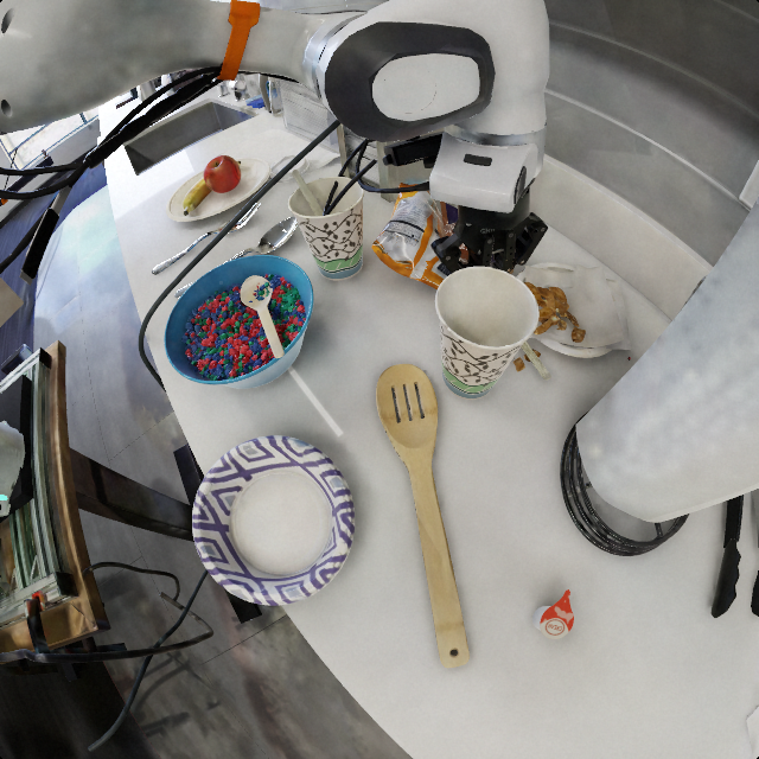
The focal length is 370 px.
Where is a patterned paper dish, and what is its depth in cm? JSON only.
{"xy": [299, 539], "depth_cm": 31.2}
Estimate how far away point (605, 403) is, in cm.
26.5
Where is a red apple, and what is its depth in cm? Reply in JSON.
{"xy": [215, 178], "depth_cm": 56.1}
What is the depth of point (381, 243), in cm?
42.3
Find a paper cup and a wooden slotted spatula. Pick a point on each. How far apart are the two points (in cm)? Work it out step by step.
Paper cup: pixel (492, 304), depth ≈ 33.5 cm
Wooden slotted spatula: pixel (406, 434), depth ≈ 35.0 cm
Difference across the image ≈ 14.9 cm
Depth difference = 35.0 - 33.5 = 1.5 cm
Total distance = sqrt(difference across the image^2 + depth difference^2) = sqrt(14.9^2 + 1.5^2) = 15.0 cm
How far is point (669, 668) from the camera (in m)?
0.205
